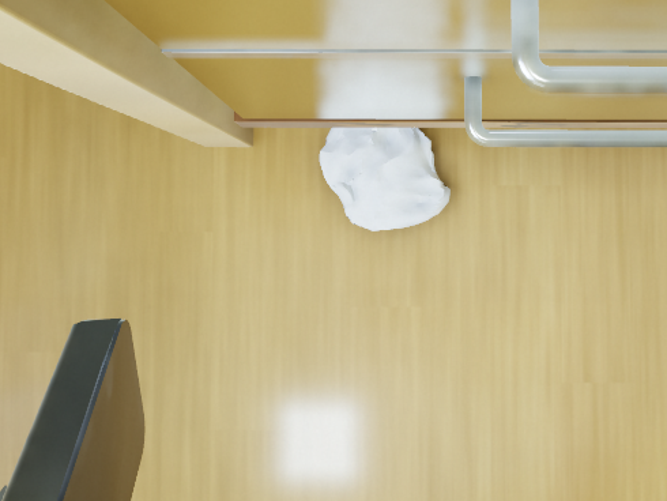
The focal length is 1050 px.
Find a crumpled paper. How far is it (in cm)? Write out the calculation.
Position in the image: (410, 194)
Edges: (327, 179), (441, 179)
Size in the image = 441 - 327 = 114 px
Real size ≈ 10.2 cm
Distance from the camera = focal length · real size / size in the image = 1050 · 10.2 / 114 = 93.9 cm
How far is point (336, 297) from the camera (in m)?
0.960
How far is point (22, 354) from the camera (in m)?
0.956
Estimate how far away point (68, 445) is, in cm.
11.2
